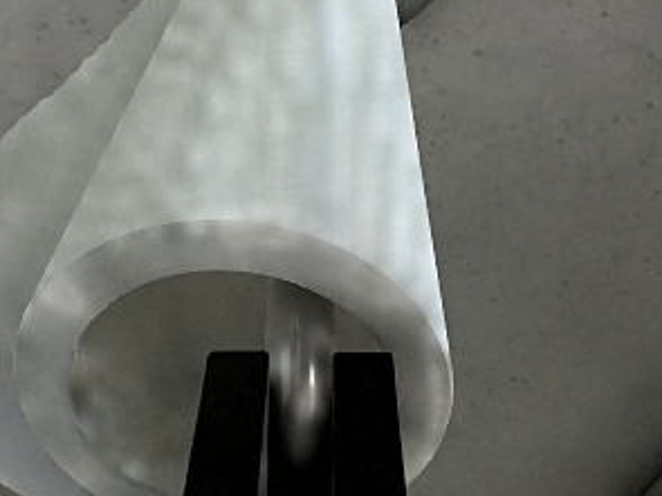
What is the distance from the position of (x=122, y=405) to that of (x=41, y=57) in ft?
1.114

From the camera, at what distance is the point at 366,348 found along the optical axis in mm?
140

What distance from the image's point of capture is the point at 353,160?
11.9 centimetres

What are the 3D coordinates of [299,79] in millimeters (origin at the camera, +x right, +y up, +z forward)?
(-5, 27, 132)

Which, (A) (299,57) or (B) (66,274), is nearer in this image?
(B) (66,274)

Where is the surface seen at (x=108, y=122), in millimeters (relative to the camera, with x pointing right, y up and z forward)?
(-53, 30, 199)

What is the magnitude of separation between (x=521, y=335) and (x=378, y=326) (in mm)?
444

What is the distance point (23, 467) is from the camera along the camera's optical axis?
13.0 centimetres

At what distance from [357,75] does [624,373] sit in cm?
46.1

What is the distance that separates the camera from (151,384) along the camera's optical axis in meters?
0.138

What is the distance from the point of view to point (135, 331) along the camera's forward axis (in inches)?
5.55

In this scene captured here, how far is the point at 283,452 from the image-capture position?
3.77 inches

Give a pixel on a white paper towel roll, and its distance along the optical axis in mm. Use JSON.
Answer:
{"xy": [97, 369], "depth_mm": 126}

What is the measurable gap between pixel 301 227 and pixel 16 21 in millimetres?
366

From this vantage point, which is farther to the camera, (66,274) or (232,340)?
(232,340)

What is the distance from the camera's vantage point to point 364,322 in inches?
4.21

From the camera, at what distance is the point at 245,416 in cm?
9.1
